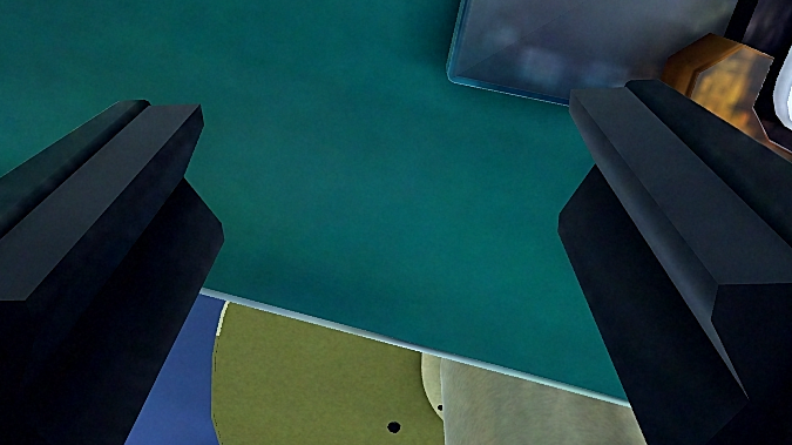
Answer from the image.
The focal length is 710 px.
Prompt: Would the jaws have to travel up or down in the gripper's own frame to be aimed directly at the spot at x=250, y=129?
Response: Down.

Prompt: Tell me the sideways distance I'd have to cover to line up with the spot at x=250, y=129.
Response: Left by 3.4 centimeters.

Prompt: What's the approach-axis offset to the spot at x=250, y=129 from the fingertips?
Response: 6.3 centimeters.

